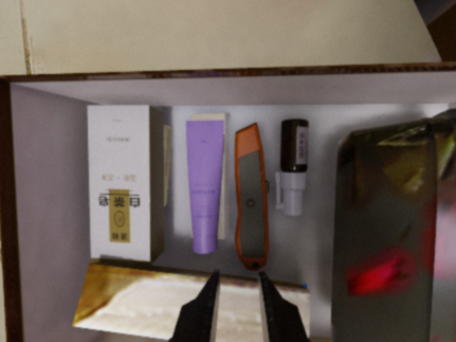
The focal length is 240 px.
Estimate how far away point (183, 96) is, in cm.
20.0
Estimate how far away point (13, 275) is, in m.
0.16
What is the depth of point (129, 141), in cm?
20.3
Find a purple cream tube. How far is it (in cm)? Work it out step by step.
Position in the image: (204, 189)
Edge pixels: (205, 120), (205, 254)
Size in pixels = 254 - 120 = 134 px
Physical size ≈ 12.0 cm
Distance from the camera = focal length * physical size / size in pixels = 240 * 12.0 / 134 = 21.5 cm
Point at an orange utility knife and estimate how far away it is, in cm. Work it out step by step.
Position in the image: (252, 227)
Edge pixels: (251, 123), (251, 271)
Size in pixels = 271 - 123 = 148 px
Physical size ≈ 14.4 cm
Distance from the camera = focal length * physical size / size in pixels = 240 * 14.4 / 148 = 23.4 cm
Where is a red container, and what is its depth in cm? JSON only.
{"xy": [413, 214], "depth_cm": 14.3}
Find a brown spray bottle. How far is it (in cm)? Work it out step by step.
Position in the image: (293, 132)
Edge pixels: (280, 162), (307, 166)
Size in pixels = sqrt((307 - 280)^2 + (166 - 162)^2) = 27 px
Physical size ≈ 2.5 cm
Distance from the camera = focal length * physical size / size in pixels = 240 * 2.5 / 27 = 22.2 cm
